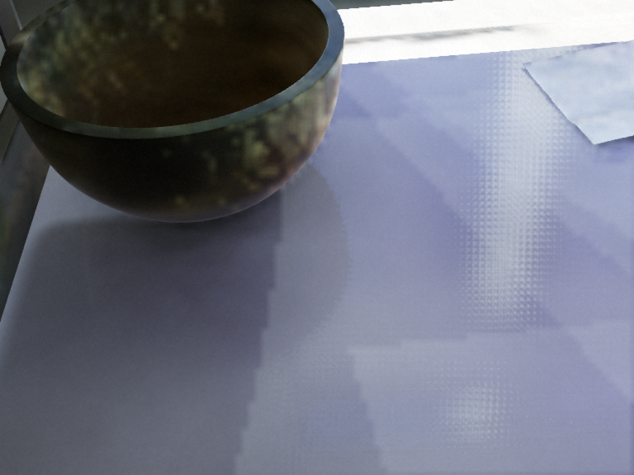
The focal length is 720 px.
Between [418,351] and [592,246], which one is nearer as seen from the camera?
[418,351]

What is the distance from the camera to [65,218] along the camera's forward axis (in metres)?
0.717

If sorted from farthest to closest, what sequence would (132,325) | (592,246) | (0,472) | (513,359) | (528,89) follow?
(528,89) → (592,246) → (132,325) → (513,359) → (0,472)

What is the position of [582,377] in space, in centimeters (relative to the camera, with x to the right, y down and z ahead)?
(20.5, 10.8, 55.2)

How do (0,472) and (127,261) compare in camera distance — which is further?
(127,261)

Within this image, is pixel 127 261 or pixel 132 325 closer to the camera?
pixel 132 325

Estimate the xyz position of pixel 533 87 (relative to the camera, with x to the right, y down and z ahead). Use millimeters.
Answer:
(256, -177, 844)

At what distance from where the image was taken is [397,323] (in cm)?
59.9

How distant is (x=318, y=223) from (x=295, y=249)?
40 millimetres

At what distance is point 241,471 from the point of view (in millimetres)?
509

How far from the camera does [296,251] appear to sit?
667 mm

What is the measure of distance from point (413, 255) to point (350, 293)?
0.074 meters

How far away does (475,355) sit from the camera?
57.1 centimetres

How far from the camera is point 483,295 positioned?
0.616m

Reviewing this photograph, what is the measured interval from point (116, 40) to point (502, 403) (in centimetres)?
54.3

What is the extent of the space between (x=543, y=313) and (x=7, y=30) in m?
0.639

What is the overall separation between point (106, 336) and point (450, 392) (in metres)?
0.287

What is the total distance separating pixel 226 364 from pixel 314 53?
13.03 inches

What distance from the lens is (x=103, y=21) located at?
29.73 inches

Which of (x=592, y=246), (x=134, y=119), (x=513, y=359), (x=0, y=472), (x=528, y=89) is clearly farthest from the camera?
(x=528, y=89)

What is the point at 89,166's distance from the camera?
0.584 m

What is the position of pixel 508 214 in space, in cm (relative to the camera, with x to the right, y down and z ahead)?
(18.4, -2.2, 68.8)

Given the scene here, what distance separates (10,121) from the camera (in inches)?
30.71
